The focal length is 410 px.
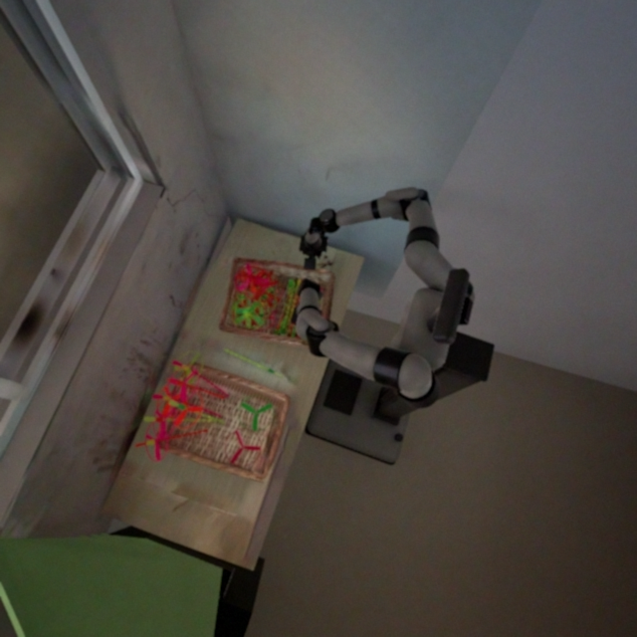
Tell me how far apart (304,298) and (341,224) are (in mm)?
299

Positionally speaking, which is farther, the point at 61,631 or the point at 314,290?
the point at 314,290

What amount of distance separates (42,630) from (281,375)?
95.9 centimetres

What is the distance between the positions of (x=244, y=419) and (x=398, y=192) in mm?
933

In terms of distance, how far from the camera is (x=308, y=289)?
1.266 m

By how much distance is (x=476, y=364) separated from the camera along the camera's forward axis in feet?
3.600

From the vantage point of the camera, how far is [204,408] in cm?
149.6

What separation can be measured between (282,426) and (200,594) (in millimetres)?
514

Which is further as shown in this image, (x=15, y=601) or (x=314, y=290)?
(x=314, y=290)

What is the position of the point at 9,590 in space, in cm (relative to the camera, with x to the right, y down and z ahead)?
(-54.6, 48.1, 73.1)

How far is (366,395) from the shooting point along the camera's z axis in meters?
2.086

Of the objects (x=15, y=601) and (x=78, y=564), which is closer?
(x=15, y=601)

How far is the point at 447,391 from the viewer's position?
1.300 metres

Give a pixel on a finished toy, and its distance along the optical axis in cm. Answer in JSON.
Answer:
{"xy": [157, 454], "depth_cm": 134.2}

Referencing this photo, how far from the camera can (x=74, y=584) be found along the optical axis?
856 mm

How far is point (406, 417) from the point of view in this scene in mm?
2067

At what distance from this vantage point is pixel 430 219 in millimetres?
1110

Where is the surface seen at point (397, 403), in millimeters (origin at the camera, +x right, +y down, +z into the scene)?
(321, 345, 1677)
